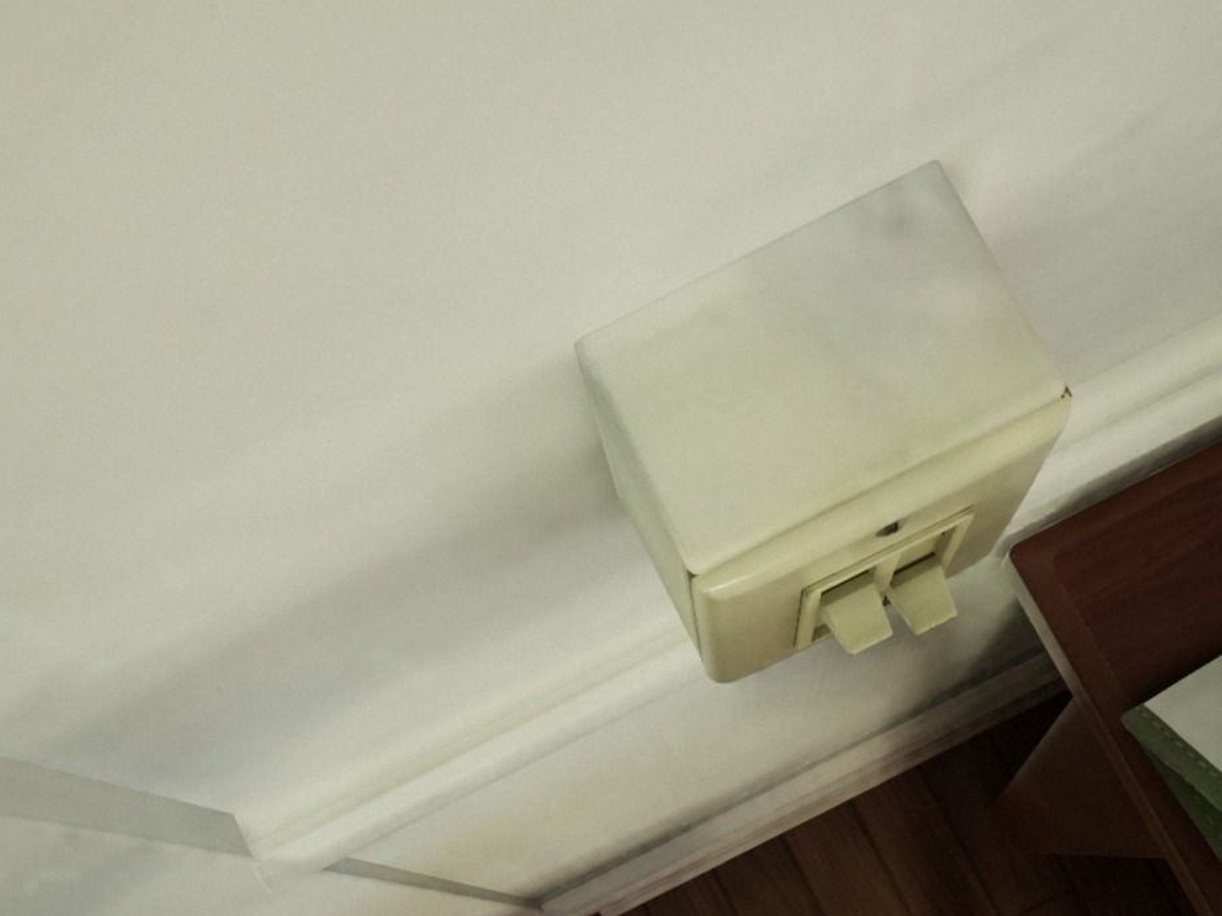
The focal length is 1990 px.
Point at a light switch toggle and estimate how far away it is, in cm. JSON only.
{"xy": [919, 596], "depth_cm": 38.7}
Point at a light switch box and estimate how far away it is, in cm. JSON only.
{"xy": [795, 356], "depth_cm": 33.1}
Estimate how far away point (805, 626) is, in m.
0.384
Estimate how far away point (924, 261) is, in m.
0.332
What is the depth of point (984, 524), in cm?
38.0
